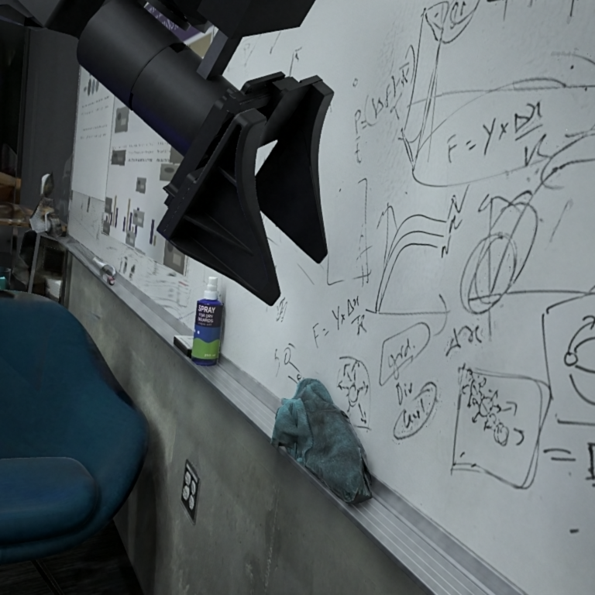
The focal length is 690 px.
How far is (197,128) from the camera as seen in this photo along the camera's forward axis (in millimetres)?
433

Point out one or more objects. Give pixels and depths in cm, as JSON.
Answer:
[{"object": "teal cloth", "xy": [331, 451], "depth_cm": 93.8}, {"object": "black marker drawing", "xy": [545, 158], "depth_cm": 68.8}]

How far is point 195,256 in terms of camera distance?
17.20 inches

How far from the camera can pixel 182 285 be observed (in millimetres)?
1775

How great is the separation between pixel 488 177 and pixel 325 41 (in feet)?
1.613

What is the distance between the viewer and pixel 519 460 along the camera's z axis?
69.8 centimetres

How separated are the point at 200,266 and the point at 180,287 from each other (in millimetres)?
158

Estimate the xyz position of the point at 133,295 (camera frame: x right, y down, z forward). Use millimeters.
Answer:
(-525, -6, 2225)

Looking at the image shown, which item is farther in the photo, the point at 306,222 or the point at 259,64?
the point at 259,64

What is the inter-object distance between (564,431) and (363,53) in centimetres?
62.5

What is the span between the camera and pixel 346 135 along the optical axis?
1049mm

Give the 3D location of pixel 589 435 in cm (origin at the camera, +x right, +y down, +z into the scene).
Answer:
(26.2, 12.3, 62.3)

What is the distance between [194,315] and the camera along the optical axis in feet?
5.498

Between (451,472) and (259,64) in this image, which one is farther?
(259,64)

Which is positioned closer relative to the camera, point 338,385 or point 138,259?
point 338,385

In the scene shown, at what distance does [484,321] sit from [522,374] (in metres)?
0.078

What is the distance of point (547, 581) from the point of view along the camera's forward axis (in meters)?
0.658

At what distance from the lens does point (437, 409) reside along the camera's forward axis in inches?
32.27
